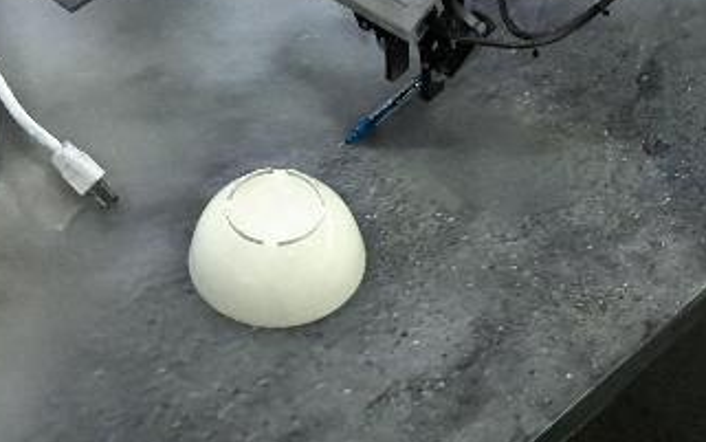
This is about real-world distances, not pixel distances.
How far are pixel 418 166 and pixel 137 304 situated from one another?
9.91 inches

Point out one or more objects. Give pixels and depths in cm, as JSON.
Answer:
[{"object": "white bowl", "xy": [300, 264], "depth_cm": 137.2}]

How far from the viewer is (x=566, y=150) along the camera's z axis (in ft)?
4.963

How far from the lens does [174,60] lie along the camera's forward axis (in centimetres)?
157.5

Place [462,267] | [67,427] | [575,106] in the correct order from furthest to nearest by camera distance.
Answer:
[575,106], [462,267], [67,427]

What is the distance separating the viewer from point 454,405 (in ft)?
4.427

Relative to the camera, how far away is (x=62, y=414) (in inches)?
52.83

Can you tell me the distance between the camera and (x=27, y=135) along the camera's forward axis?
1.518 meters

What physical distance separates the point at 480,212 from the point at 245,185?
0.189m

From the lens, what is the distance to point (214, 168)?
1.497 metres

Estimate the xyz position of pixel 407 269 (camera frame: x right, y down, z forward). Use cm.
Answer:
(4.1, 3.6, 143.1)

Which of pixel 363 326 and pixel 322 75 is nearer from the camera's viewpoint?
pixel 363 326

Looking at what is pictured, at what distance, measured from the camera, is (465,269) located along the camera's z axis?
1432 millimetres

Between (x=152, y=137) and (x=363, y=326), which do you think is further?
(x=152, y=137)

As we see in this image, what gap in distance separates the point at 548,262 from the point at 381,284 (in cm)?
12.8

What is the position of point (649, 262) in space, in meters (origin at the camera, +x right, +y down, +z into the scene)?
(0.224, 0.031, 1.437)

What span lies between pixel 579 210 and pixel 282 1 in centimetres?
33.0

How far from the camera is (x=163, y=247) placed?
1443 mm
